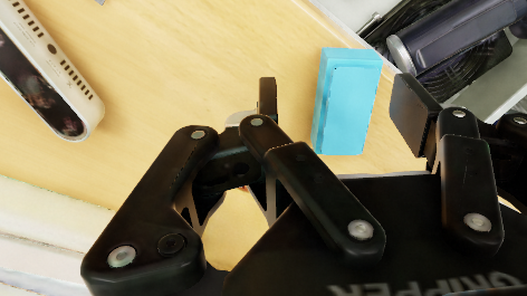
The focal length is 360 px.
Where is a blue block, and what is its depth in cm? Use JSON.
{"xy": [329, 126], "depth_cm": 21.5}
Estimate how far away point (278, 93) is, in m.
0.23
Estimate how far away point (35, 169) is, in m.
0.24
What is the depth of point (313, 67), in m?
0.22
